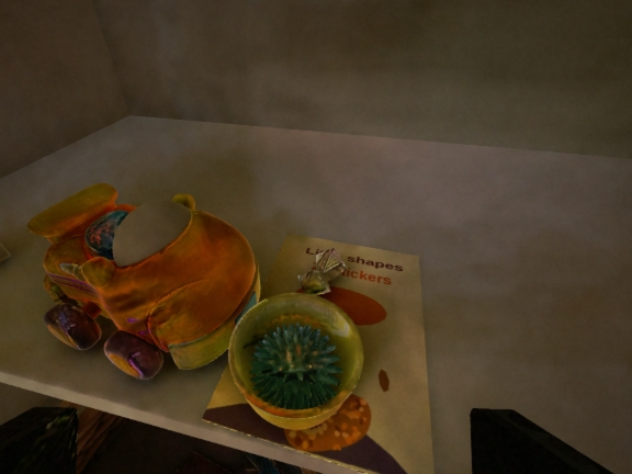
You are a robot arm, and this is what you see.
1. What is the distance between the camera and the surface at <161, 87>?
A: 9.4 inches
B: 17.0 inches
B
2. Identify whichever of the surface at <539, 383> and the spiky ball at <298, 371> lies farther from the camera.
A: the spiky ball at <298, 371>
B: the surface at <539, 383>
B
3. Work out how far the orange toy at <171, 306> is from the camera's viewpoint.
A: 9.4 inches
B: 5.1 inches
B
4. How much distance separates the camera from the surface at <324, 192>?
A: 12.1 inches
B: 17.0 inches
A
